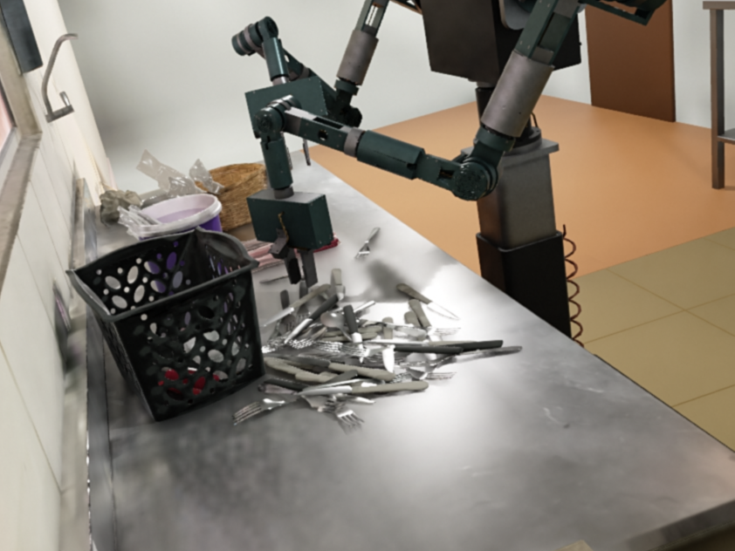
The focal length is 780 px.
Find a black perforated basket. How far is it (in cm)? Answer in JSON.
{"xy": [140, 349], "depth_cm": 108.4}
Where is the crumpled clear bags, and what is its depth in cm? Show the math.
Pixel: (176, 183)
Edges: (136, 168), (221, 185)
Size in pixels = sqrt((221 - 136)^2 + (185 - 168)^2) = 87 px
Physical size: about 21.3 cm
Distance = focal length * physical size / size in pixels = 780 * 21.3 / 87 = 191.0 cm
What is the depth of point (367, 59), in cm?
182.4
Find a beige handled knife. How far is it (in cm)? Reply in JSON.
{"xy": [334, 366], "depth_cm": 114.6}
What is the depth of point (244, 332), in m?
1.153
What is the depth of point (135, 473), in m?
1.035
